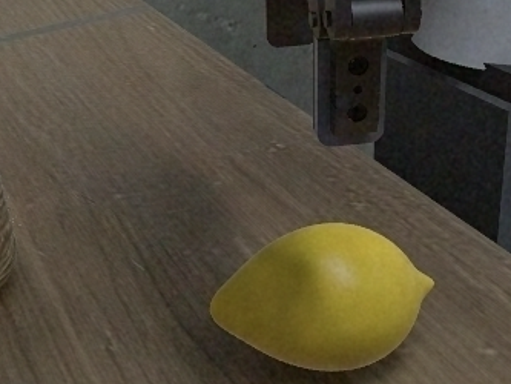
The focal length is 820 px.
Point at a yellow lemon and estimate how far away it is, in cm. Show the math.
Location: (286, 315)
Edges: (253, 255), (404, 339)
Size in pixels = √((404 − 253)² + (339 − 255)²) = 173 px
Actual size ≈ 6.8 cm
Distance = focal length × actual size / size in pixels = 820 × 6.8 / 173 = 32.2 cm
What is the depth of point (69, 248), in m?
0.445
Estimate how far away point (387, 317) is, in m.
0.319
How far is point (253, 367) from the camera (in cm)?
35.2
